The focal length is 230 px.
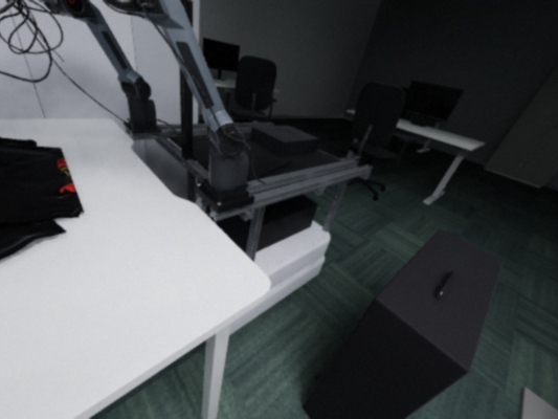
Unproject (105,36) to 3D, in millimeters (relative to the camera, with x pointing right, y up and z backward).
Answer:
(-551, 545, -706)

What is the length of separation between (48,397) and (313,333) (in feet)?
3.681

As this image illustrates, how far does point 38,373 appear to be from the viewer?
0.891ft

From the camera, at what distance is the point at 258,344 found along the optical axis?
3.598ft

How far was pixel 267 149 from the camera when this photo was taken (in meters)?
1.093

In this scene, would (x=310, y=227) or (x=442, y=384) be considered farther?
(x=310, y=227)

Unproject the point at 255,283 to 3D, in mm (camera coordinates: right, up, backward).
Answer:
(-48, -145, -458)

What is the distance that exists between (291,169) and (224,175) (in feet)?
1.482

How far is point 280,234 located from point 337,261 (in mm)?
725

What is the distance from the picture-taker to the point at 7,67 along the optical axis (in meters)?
0.833

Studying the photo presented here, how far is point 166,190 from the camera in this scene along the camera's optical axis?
0.668 metres

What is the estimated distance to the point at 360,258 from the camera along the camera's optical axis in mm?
1793

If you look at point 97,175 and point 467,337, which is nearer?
point 467,337

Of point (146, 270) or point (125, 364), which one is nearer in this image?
point (125, 364)

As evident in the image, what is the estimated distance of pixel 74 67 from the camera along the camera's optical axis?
96.2 cm

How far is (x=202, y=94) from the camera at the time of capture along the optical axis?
1.460 feet

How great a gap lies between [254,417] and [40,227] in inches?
36.96
